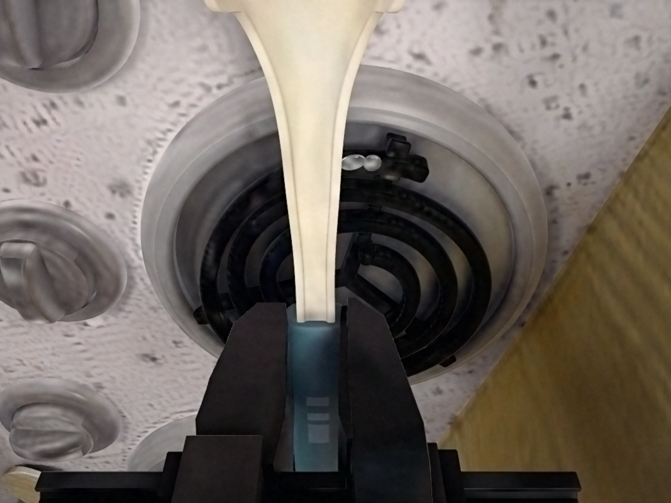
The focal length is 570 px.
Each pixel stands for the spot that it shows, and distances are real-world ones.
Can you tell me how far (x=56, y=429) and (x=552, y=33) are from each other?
0.246 metres

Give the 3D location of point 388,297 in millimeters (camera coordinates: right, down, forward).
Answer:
(19, 16, 203)

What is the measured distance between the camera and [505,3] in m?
0.149

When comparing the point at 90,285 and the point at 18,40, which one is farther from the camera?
the point at 90,285

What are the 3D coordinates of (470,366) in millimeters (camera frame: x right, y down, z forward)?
(57, 49, 240)

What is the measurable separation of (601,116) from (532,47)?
3.2 cm

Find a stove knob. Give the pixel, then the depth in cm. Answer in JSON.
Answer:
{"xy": [31, 273], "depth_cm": 18.5}

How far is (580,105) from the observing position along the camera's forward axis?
16.6 centimetres

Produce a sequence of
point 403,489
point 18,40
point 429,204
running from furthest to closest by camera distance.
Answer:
point 429,204 → point 18,40 → point 403,489

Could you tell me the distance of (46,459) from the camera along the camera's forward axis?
248mm

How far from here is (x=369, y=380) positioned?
0.109 m

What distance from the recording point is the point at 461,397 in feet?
0.832

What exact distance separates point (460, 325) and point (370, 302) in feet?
0.109

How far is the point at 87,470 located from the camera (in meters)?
0.295

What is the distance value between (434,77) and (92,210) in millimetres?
119

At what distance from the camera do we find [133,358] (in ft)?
0.783

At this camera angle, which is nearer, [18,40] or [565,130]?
[18,40]

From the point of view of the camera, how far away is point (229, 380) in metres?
0.109
